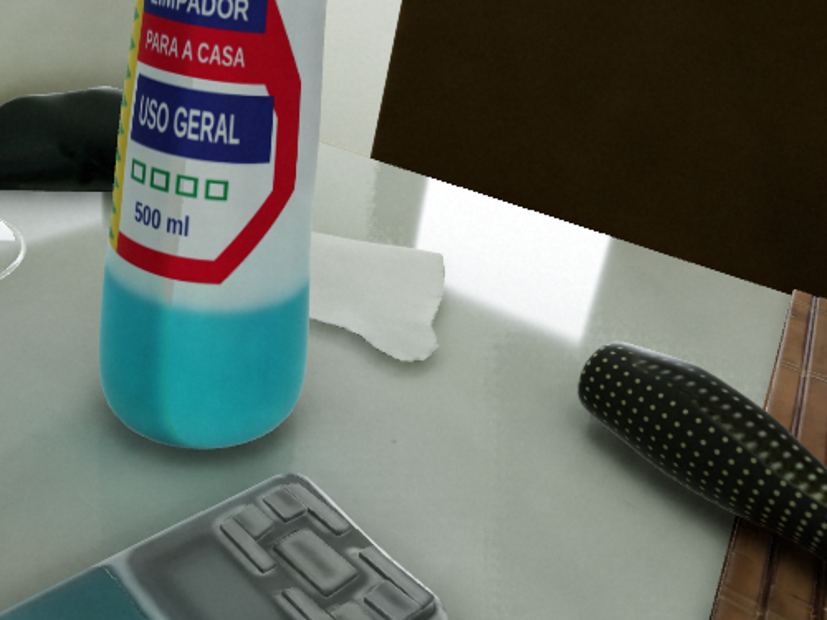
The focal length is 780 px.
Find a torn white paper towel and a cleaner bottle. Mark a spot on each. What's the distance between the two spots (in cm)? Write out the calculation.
Torn white paper towel: at (402, 318), depth ≈ 33.0 cm
Cleaner bottle: at (199, 25), depth ≈ 19.5 cm
Offset in the image plane ≈ 10.6 cm
Depth offset = 33.0 − 19.5 = 13.5 cm
Straight-line distance = √(offset in the image plane² + depth offset²) = √(10.6² + 13.5²) = 17.2 cm
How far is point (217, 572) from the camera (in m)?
0.18
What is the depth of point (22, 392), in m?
0.26
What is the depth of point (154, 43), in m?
0.20
